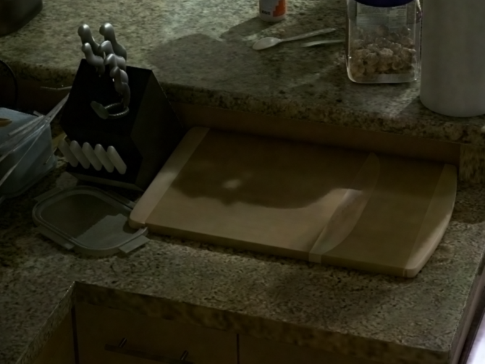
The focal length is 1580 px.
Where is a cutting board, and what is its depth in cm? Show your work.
Pixel: (398, 238)
Edges: (156, 175), (448, 224)
Span in the image = sqrt((448 - 156)^2 + (224 - 175)^2) = 296 px
Physical span: about 49.7 cm
Distance from the camera = focal length * physical span / span in the image = 1580 * 49.7 / 296 = 265.3 cm
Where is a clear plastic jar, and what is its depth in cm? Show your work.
Pixel: (381, 50)
Edges: (345, 36), (420, 37)
Span in the image = sqrt((420 - 345)^2 + (37 - 36)^2) = 75 px
Physical span: about 12.9 cm
Distance from the camera = focal length * physical span / span in the image = 1580 * 12.9 / 75 = 271.8 cm
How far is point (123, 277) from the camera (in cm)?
248.2
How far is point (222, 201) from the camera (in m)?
2.628
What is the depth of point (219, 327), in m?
2.407
